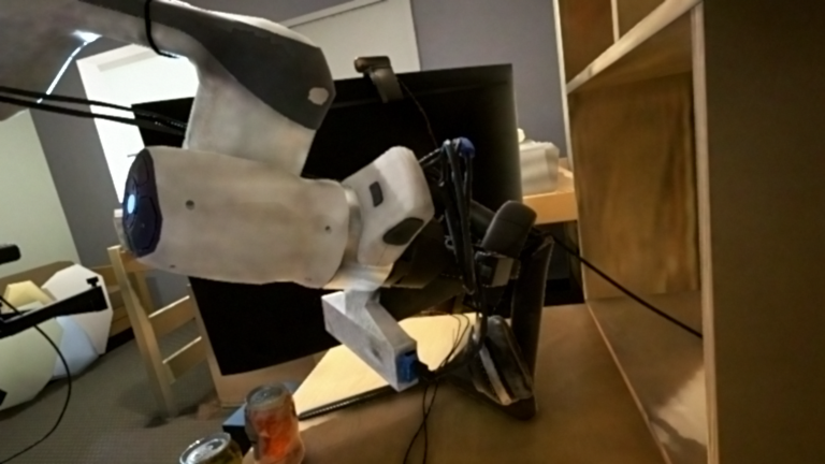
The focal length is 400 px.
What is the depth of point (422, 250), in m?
0.34
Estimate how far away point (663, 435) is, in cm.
49.6
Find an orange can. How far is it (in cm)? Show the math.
Location: (266, 416)
Edge pixels: (246, 430), (298, 420)
Size in the image = √((298 − 246)² + (430 − 420)²) = 53 px
True size ≈ 7.1 cm
Depth = focal length × true size ÷ size in the image = 400 × 7.1 ÷ 53 = 53.6 cm
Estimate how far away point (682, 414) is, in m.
0.53
